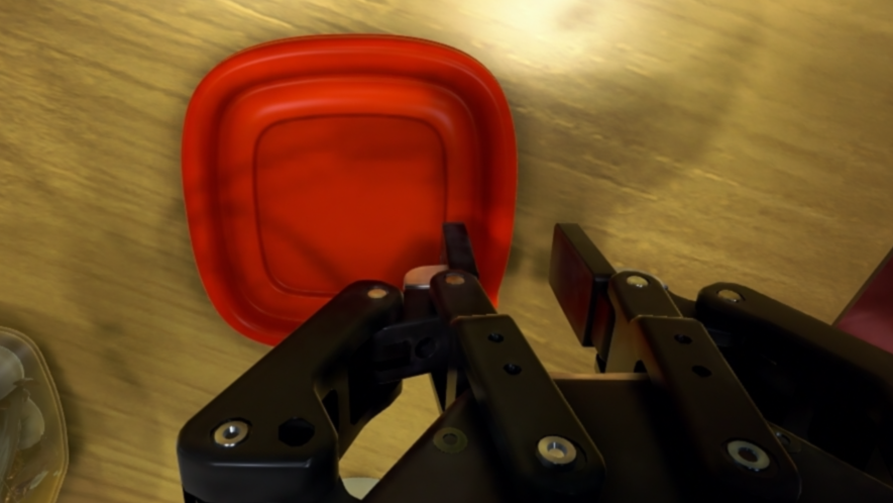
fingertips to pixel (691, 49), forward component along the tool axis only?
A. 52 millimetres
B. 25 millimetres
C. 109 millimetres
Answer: B
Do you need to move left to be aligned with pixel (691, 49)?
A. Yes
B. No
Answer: B
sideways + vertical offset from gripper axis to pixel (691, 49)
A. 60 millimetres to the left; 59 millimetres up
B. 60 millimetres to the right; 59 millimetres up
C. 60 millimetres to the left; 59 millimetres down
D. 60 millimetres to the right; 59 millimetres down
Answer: B
